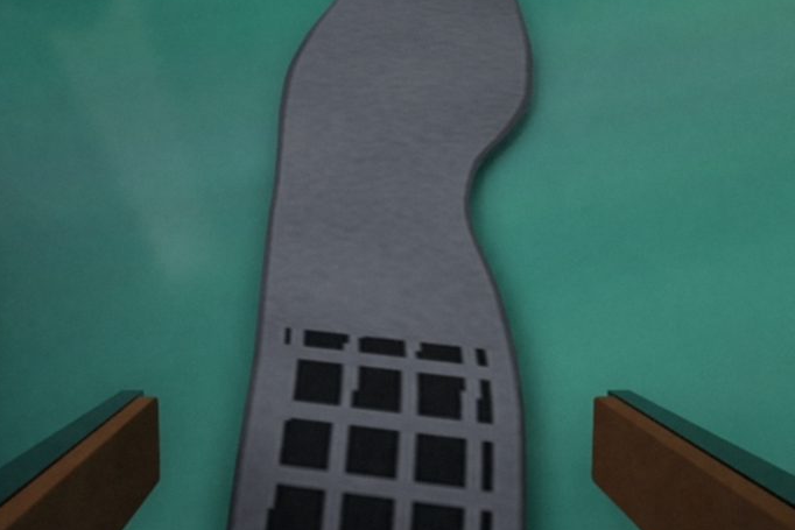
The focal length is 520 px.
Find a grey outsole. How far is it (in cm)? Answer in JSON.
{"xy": [412, 479], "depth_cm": 10.3}
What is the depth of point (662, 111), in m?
0.189
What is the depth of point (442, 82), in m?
0.188
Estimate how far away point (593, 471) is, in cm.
8.9
